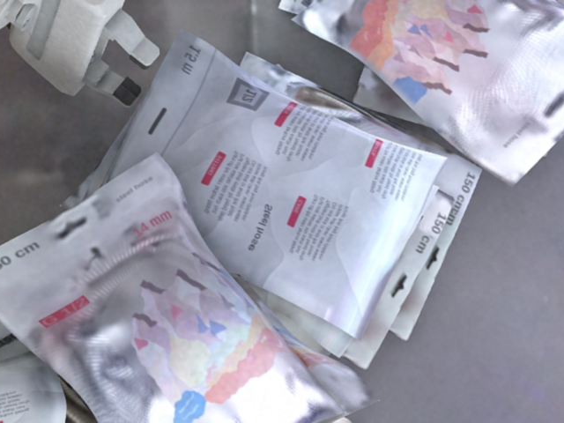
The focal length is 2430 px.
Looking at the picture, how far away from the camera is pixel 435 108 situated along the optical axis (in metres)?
2.132

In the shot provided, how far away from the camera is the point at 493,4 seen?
7.115ft

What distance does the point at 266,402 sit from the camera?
1.873 meters

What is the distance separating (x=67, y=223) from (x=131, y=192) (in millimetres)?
57

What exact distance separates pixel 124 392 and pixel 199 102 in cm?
29.1

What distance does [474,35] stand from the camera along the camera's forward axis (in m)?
2.158

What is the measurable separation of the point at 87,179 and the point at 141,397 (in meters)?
0.299

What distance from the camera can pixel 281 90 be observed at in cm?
215.0

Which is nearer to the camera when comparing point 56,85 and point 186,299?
point 186,299

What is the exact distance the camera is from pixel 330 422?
6.204 feet

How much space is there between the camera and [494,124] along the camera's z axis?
213.5 centimetres

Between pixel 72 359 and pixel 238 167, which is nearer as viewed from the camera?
pixel 72 359

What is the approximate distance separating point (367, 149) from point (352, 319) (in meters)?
0.145

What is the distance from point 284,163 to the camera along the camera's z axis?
1.999m

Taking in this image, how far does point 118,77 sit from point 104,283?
0.227 m

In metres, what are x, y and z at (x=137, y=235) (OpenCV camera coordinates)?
(-0.114, 0.019, 1.922)

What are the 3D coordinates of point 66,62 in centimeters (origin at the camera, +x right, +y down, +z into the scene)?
(-17.9, -12.4, 202.3)

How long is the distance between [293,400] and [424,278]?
0.269 meters

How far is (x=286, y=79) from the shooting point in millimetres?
2159

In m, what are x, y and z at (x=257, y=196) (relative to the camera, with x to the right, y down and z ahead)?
(-0.020, -0.012, 1.987)

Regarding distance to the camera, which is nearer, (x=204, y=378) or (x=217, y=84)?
(x=204, y=378)
